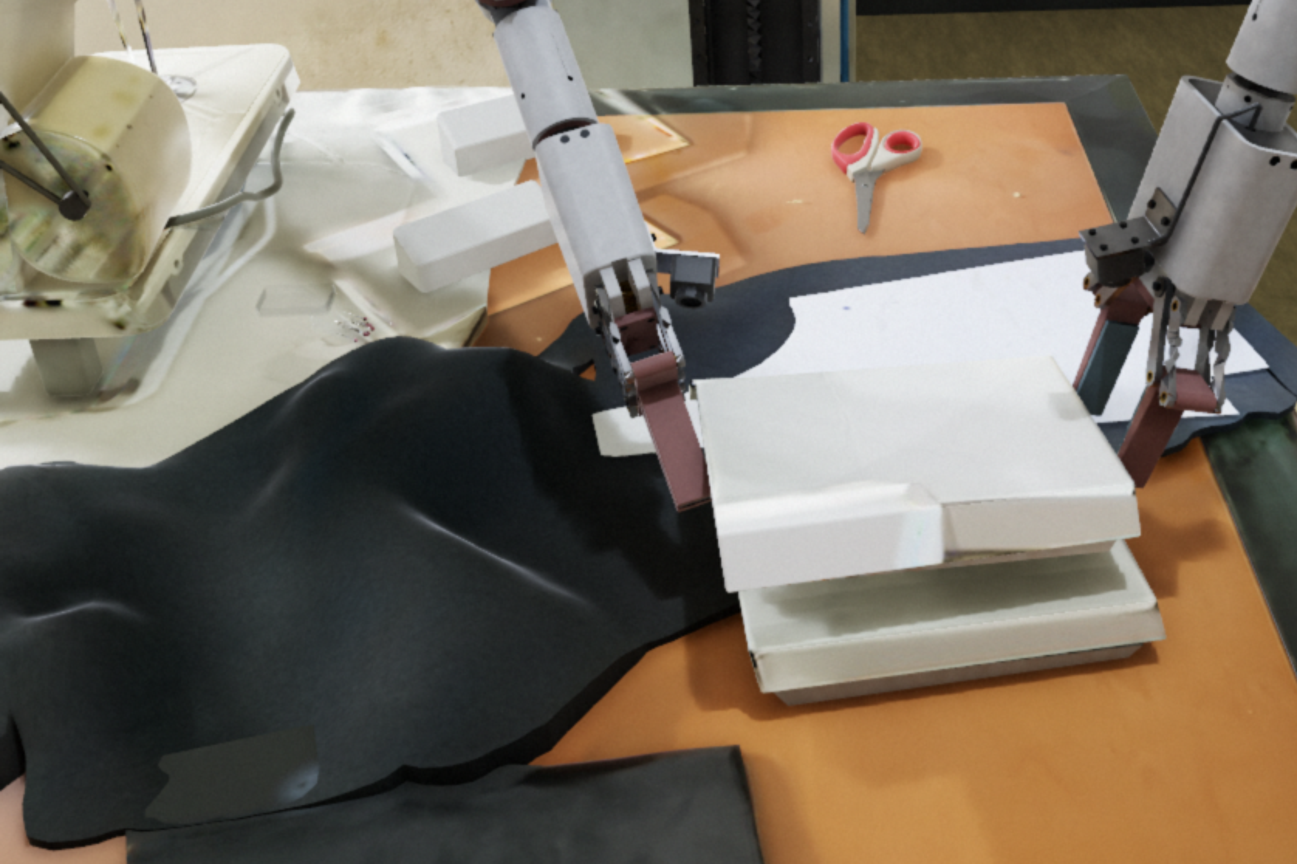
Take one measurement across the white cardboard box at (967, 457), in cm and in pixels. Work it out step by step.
Physical size ≈ 20.7 cm
Opposite edges: (710, 486), (1109, 442)
Size in pixels = √((1109 - 710)² + (486 - 442)²) = 401 px
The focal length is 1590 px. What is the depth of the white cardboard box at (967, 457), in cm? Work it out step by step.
Distance = focal length × physical size / size in pixels = 1590 × 20.7 / 401 = 82.1 cm
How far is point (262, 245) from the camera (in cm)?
119.0
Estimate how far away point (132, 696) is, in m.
0.784
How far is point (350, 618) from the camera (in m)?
0.807
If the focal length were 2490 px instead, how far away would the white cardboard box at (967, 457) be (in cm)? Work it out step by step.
Distance = focal length × physical size / size in pixels = 2490 × 20.7 / 401 = 128.5 cm
